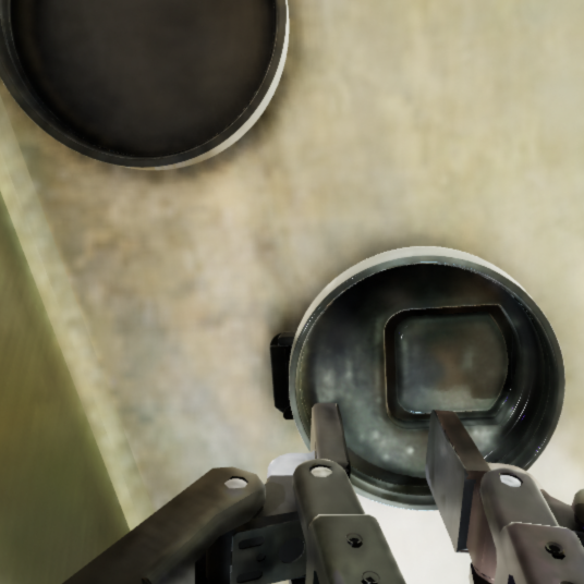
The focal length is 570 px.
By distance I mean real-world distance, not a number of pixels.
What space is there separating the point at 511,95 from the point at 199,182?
118mm

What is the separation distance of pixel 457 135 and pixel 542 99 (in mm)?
33

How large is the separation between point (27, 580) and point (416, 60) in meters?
0.203

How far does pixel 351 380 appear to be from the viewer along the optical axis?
214 mm

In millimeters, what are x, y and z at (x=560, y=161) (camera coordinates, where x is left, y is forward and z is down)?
(-101, 212, -49)

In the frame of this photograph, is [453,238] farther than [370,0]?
Yes

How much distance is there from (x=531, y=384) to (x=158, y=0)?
0.190 meters

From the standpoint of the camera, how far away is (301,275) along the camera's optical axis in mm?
216

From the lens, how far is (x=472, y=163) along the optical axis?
0.691 ft

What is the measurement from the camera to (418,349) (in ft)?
0.699

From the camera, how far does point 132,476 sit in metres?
0.230

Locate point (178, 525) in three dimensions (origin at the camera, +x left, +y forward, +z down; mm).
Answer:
(20, 102, 42)

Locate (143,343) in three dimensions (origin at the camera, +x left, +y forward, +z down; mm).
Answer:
(57, 219, 20)

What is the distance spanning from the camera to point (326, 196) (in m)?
0.210

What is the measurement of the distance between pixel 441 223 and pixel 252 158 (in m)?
0.076

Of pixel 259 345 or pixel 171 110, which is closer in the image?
pixel 171 110

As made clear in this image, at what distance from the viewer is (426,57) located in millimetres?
201

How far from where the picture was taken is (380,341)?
210 millimetres

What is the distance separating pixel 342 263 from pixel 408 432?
2.74 inches

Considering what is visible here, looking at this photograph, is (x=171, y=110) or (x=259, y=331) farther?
(x=259, y=331)

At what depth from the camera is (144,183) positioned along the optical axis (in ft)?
0.675
